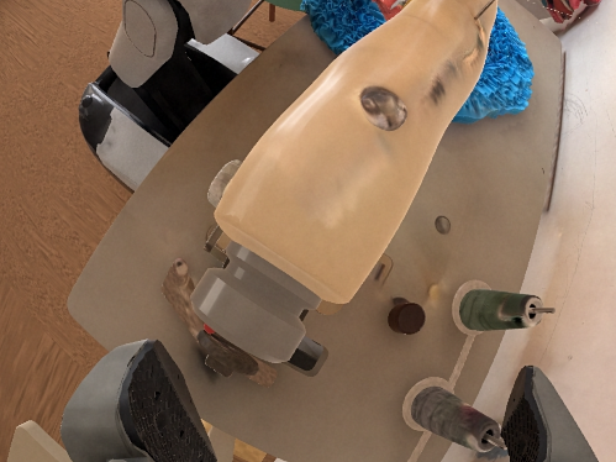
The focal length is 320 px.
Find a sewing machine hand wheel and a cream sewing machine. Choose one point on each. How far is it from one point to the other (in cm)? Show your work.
Sewing machine hand wheel: pixel (262, 294), depth: about 16.5 cm
Cream sewing machine: pixel (277, 208), depth: about 15.5 cm
Offset across the image: about 5.0 cm
Depth offset = 16.5 - 15.5 = 1.0 cm
Distance = sqrt(offset across the image^2 + depth offset^2) = sqrt(5.0^2 + 1.0^2) = 5.1 cm
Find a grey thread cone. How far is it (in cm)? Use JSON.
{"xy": [442, 410], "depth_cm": 27.9}
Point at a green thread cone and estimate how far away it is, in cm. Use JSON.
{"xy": [505, 304], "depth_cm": 31.1}
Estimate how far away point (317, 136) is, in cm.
16.7
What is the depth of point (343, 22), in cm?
47.7
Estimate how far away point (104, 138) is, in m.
0.73
